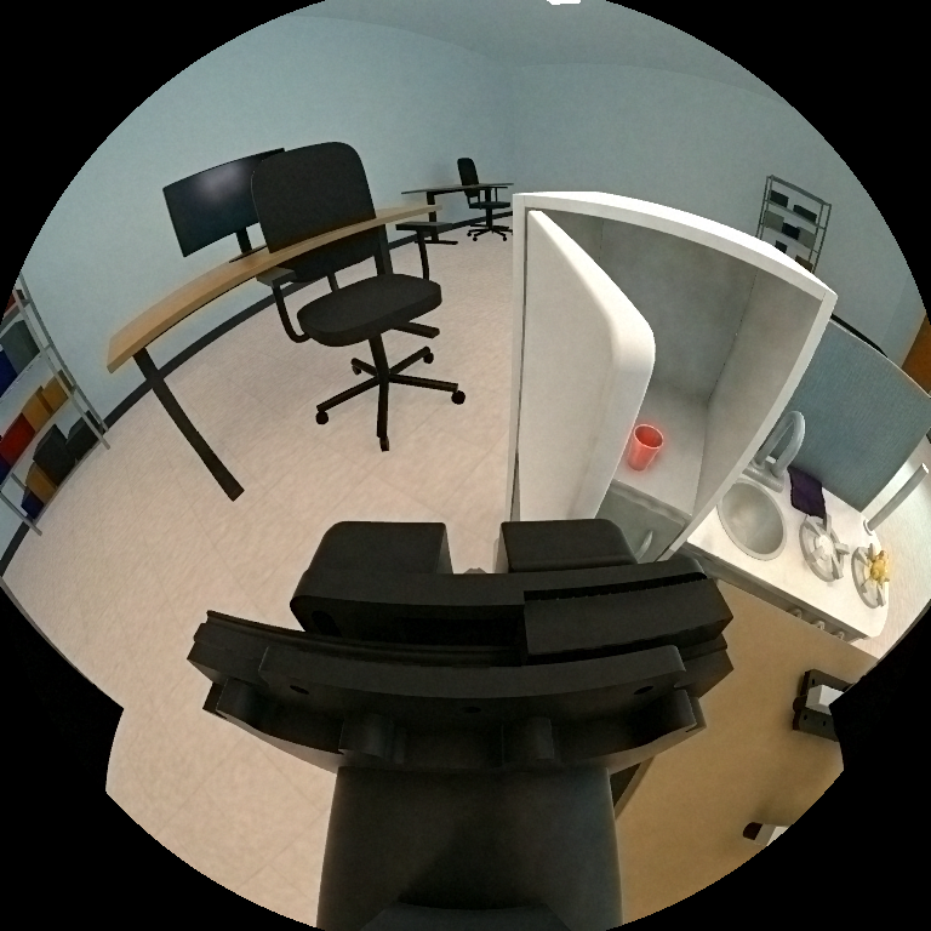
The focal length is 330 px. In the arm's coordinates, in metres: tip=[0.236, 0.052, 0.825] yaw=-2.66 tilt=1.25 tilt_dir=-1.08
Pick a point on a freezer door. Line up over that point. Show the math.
Freezer door: pixel (572, 376)
Going straight down, the gripper lands at: (485, 677)
Gap right in the image ≈ 0.041 m
Gap up in the image ≈ 0.041 m
Image right, in the arm's axes = (cos(yaw), sin(yaw)) = (cos(-2.66), sin(-2.66)) = (-0.886, -0.463)
Image up, in the arm's axes = (-sin(yaw), cos(yaw)) = (0.463, -0.886)
Move = gap right · image right + gap up · image up = 0.041 · (-0.886, -0.463) + 0.041 · (0.463, -0.886) = (-0.017, -0.055) m
New position = tip + move = (0.236, 0.052) + (-0.017, -0.055) = (0.219, -0.003) m
Distance to move = √((-0.017)² + (-0.055)²) = 0.058 m
Lined up before the move (within 0.02 m)? 0.058 ≥ 0.02, so no
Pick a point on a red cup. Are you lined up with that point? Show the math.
Red cup: pixel (641, 447)
Going straight down, the gripper lands at: (485, 677)
Gap right in the image ≈ 0.209 m
Gap up in the image ≈ 0.204 m
Image right, in the arm's axes = (cos(yaw), sin(yaw)) = (cos(-2.66), sin(-2.66)) = (-0.886, -0.463)
Image up, in the arm's axes = (-sin(yaw), cos(yaw)) = (0.463, -0.886)
Move = gap right · image right + gap up · image up = 0.209 · (-0.886, -0.463) + 0.204 · (0.463, -0.886) = (-0.091, -0.278) m
New position = tip + move = (0.236, 0.052) + (-0.091, -0.278) = (0.145, -0.226) m
Distance to move = √((-0.091)² + (-0.278)²) = 0.293 m
Lined up (within 0.02 m)? 0.293 ≥ 0.02, so no
